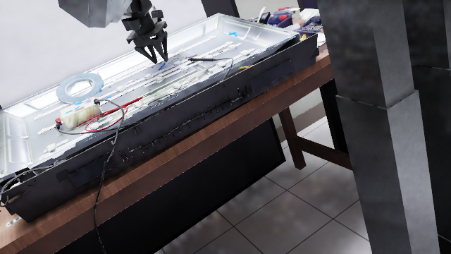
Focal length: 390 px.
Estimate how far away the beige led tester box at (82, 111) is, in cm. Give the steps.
Real span ≈ 11.5 cm
Edge pixels: (56, 122), (99, 105)
Span in the image = √((99 − 56)² + (122 − 105)²) = 46 px
Distance = focal length × real span ÷ span in the image = 390 × 11.5 ÷ 46 = 97.5 cm
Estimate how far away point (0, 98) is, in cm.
107.5
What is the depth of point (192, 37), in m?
1.228
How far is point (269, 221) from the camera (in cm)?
160.4
